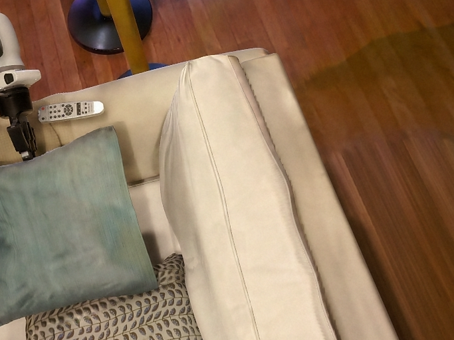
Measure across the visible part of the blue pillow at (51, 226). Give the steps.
Real span ≈ 33.9 cm
Edges: (35, 157), (71, 305)
Span in the image = √((71 − 35)² + (305 − 157)²) = 152 px
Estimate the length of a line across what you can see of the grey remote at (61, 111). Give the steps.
Real span ≈ 17.0 cm
Edges: (37, 115), (104, 105)
Span in the image = √((104 − 37)² + (115 − 105)²) = 68 px
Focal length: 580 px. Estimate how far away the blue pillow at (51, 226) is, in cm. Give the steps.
Depth = focal length × real span / span in the image = 580 × 33.9 / 152 = 129.4 cm
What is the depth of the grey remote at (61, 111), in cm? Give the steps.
Depth = focal length × real span / span in the image = 580 × 17.0 / 68 = 145.0 cm
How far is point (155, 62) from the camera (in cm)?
232.7
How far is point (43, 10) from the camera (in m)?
2.482
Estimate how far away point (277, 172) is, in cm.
118.0
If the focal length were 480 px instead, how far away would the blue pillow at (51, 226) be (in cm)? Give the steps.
Depth = focal length × real span / span in the image = 480 × 33.9 / 152 = 107.1 cm
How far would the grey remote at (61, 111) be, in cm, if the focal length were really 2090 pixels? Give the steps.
Depth = focal length × real span / span in the image = 2090 × 17.0 / 68 = 522.5 cm
